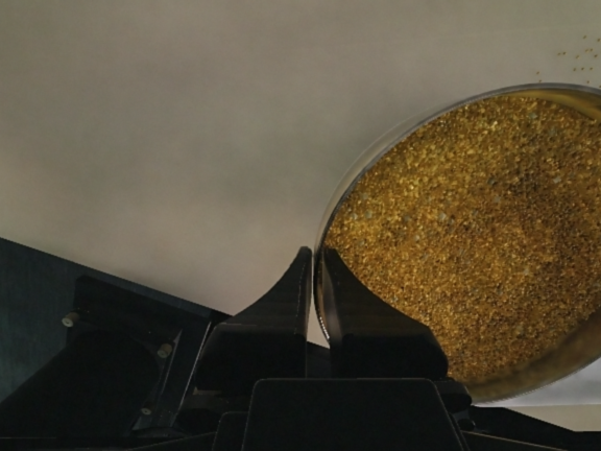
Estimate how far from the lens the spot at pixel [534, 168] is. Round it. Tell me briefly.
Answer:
It's about 0.10 m away.
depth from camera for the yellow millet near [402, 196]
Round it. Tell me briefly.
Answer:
0.11 m or so.
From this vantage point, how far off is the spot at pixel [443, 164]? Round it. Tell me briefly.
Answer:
Approximately 0.10 m.
